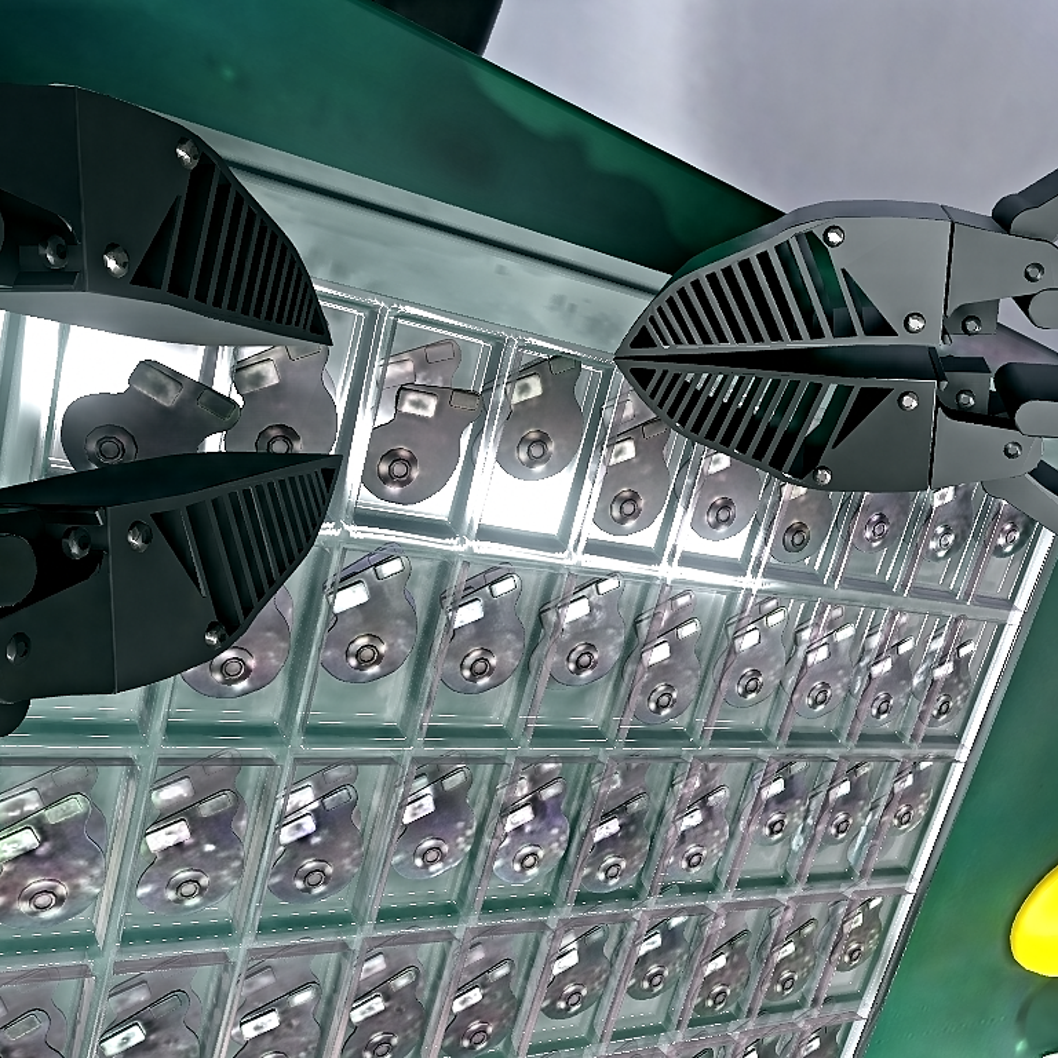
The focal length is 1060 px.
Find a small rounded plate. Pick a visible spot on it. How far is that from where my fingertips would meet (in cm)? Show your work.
Where the fingertips would meet: pixel (262, 400), depth ≈ 18.1 cm
Small rounded plate: pixel (424, 430), depth ≈ 21.4 cm
Forward = object depth − fingertip depth = 21.4 − 18.1 = 3.3 cm
Right of the fingertips ≈ 2.1 cm
Down from the fingertips ≈ 0.2 cm
Straight-line distance = √(forward² + right² + down²) = √(3.3² + 2.1² + 0.2²) = 3.9 cm
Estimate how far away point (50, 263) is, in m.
0.113
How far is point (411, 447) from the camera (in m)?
0.214
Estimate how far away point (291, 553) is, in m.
0.165
